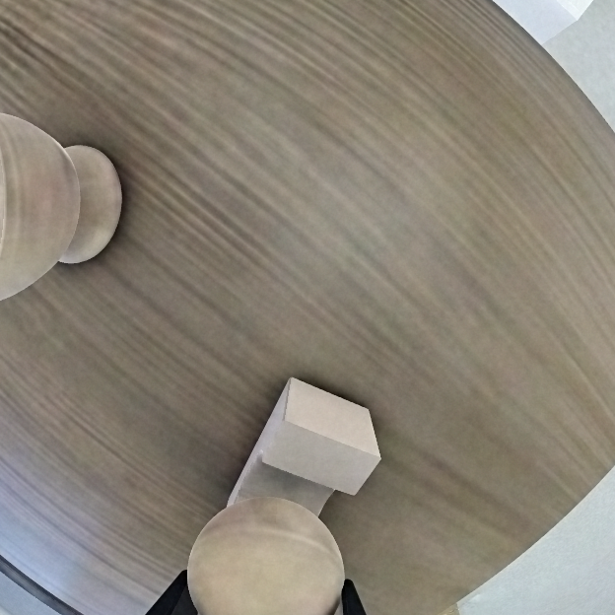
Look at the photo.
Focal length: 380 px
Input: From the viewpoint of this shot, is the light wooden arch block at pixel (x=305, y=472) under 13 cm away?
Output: Yes
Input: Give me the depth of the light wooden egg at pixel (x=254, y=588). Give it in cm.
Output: Depth: 6.5 cm.
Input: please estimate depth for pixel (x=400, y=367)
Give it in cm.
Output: Looks like 12.3 cm.
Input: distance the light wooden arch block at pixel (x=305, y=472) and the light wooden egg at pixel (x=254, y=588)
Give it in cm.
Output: It comes to 3.9 cm.
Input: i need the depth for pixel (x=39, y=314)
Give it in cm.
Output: Around 12.3 cm.
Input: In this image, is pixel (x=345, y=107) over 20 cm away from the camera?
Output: No
